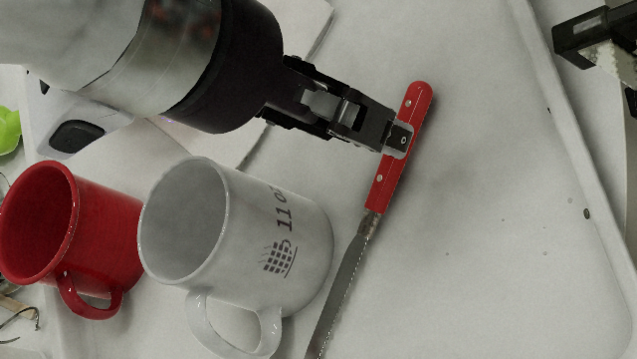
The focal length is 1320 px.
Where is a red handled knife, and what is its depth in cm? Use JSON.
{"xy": [332, 305], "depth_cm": 82.8}
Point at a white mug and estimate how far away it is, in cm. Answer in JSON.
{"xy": [196, 219], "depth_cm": 85.9}
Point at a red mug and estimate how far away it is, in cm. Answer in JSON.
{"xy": [53, 218], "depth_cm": 99.5}
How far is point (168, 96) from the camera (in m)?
0.646
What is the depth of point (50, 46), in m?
0.599
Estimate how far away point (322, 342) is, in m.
0.824
